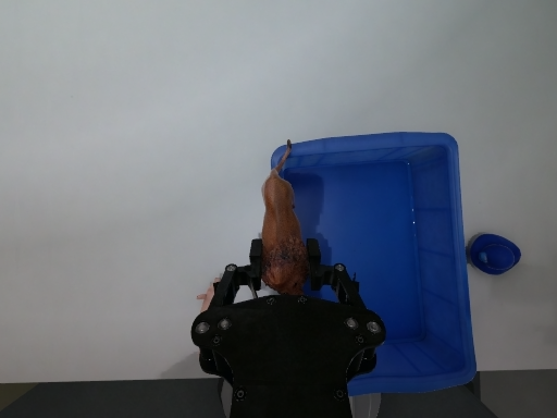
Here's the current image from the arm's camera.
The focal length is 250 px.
- What's the distance from my viewpoint to the spot at pixel column 22, row 266?
- 0.316 metres
- how far is it the spot at pixel column 506, row 230 to the spot at pixel column 283, row 286
- 0.322 metres
- hey which is further back, the spot at pixel column 373, row 85 or the brown animal figurine near column 276, row 246
- The spot at pixel column 373, row 85
- Compared with the spot at pixel column 283, row 286, is the spot at pixel column 362, row 188 closer to the camera? Return a boolean.
- False
- How far is the spot at pixel column 373, row 85 to the brown animal figurine near column 276, row 246?
- 0.264 metres
- Estimate depth: the spot at pixel column 60, row 274.
- 0.315 metres
- What's the range from the camera to the spot at pixel column 485, row 180?
- 0.312 metres
